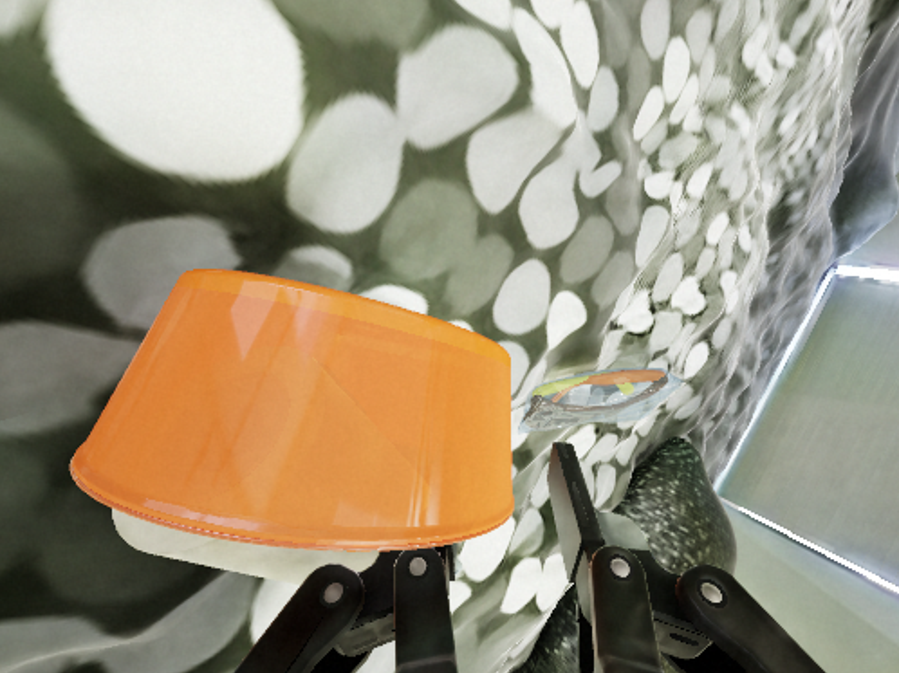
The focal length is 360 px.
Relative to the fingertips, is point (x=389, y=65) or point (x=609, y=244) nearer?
Point (x=389, y=65).
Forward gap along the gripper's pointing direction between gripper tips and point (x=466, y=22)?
0.058 m.
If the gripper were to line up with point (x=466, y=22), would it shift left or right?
Left.
